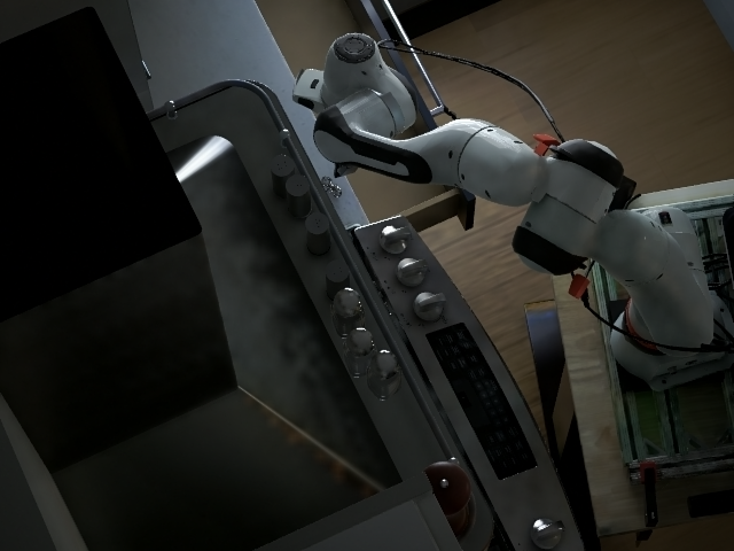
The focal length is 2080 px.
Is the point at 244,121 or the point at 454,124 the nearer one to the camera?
the point at 244,121

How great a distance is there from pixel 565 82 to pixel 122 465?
8.361 ft

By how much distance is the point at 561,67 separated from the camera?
15.800 ft

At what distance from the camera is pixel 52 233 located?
2510 mm

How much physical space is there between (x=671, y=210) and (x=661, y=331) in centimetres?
20.7

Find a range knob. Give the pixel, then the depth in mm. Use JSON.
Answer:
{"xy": [388, 240], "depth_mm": 3665}

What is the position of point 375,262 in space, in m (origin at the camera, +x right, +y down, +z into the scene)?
(0.015, -0.023, 3.667)

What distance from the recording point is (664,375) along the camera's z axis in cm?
371.5

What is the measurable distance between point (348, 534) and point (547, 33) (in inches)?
120.41

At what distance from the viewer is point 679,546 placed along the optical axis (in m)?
4.431

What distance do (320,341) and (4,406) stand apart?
0.756 m

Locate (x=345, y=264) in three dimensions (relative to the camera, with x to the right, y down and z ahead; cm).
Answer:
(-2.8, -1.4, 275.9)

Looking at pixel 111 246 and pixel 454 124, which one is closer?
pixel 111 246

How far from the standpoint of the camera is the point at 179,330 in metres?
2.189

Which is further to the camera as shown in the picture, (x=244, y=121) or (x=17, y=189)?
(x=244, y=121)

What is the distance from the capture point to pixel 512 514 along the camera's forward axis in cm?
351.7

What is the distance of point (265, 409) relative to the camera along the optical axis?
2501 millimetres

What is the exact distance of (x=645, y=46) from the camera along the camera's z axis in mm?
4832
